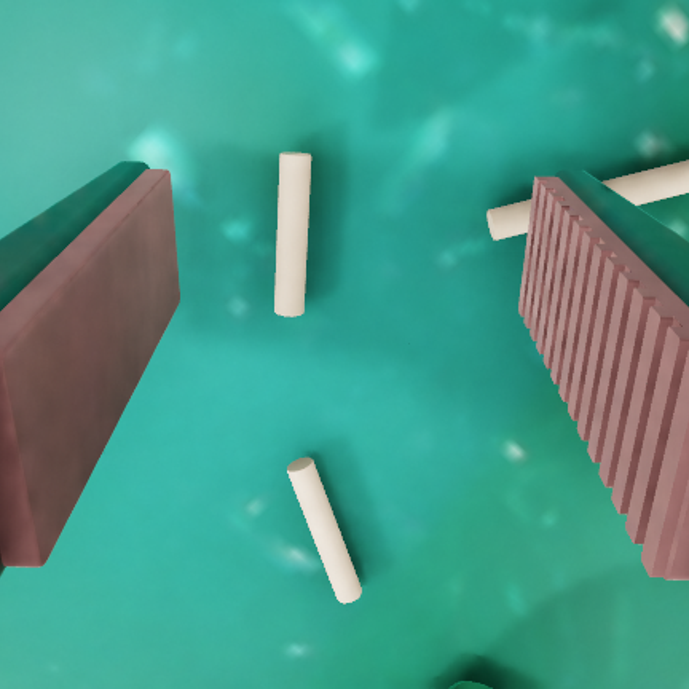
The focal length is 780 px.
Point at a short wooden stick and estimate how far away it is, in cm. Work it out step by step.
Location: (345, 570)
Edges: (297, 459), (351, 601)
Size in pixels = sqrt((351 - 297)**2 + (601 - 459)**2) = 152 px
Actual size ~ 3.0 cm
Depth = focal length * actual size / size in pixels = 780 * 3.0 / 152 = 15.4 cm
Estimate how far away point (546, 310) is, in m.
0.097
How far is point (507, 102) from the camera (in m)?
0.129
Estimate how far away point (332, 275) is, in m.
0.137
